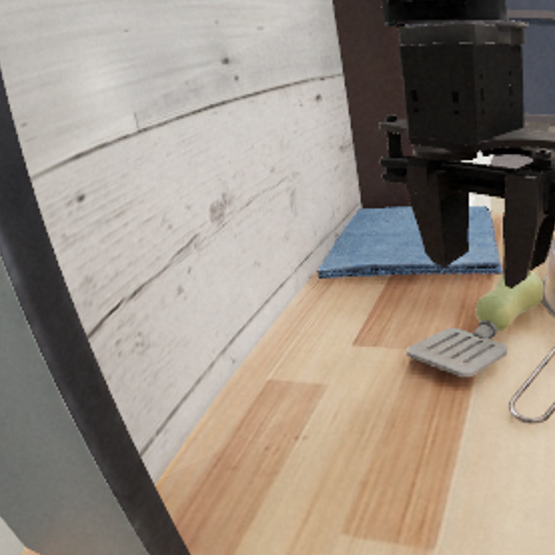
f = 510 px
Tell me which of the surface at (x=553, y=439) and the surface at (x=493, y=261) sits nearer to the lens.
the surface at (x=553, y=439)
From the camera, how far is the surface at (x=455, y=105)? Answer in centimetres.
approximately 16.3 cm
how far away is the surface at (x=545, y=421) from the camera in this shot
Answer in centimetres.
approximately 16.8 cm
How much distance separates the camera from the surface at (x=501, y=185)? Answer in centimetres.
approximately 19.5 cm
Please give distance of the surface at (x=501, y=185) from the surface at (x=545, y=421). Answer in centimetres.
approximately 9.6 cm
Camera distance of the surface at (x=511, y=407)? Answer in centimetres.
approximately 17.4 cm
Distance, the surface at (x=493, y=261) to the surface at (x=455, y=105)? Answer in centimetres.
approximately 14.3 cm
